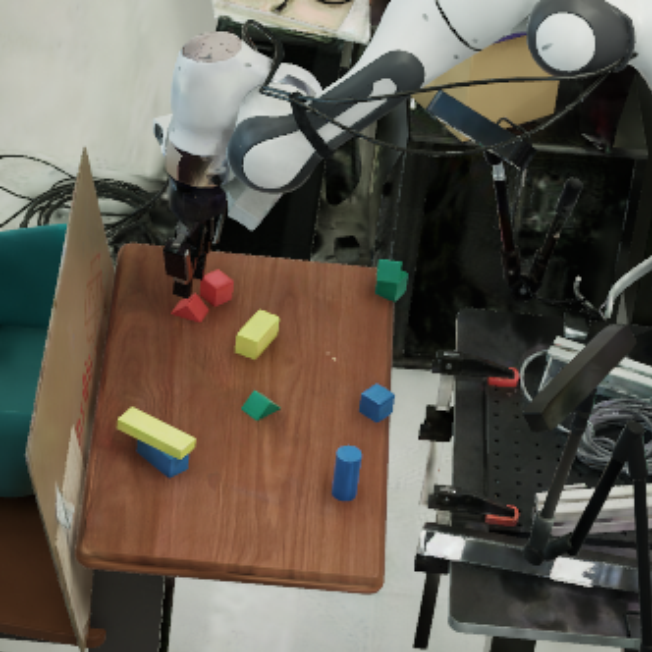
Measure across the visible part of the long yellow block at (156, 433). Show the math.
True span ≈ 9.3 cm
Endpoints: (121, 416), (190, 450)
Span in the image = √((190 − 121)² + (450 − 416)²) = 77 px
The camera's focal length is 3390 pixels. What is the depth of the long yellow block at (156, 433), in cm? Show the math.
Distance from the camera = focal length × true span ÷ span in the image = 3390 × 9.3 ÷ 77 = 409.4 cm
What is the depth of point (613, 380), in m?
4.220
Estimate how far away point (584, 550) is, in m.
4.002
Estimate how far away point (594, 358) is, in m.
3.747
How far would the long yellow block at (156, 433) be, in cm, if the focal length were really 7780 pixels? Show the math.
Distance from the camera = focal length × true span ÷ span in the image = 7780 × 9.3 ÷ 77 = 939.7 cm
